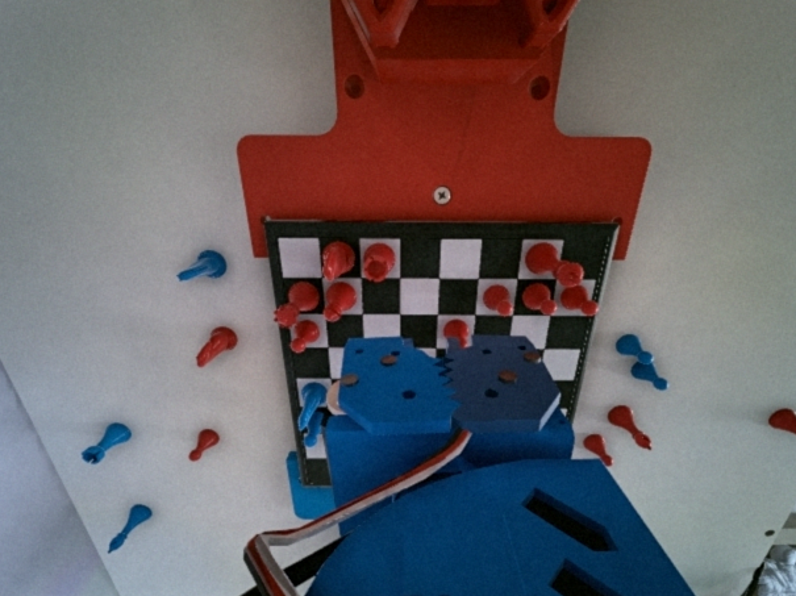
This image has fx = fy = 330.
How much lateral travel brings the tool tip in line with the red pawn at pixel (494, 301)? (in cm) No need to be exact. right: 4 centimetres
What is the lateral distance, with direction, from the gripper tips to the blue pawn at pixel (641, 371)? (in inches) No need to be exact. right: 6 inches
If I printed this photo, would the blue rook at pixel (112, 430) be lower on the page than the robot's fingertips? yes
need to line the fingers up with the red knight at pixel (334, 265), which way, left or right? left
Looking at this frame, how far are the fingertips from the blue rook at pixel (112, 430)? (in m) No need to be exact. 0.24 metres
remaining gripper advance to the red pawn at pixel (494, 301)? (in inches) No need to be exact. 1 inch
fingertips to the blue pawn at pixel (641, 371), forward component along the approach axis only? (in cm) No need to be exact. 5 centimetres
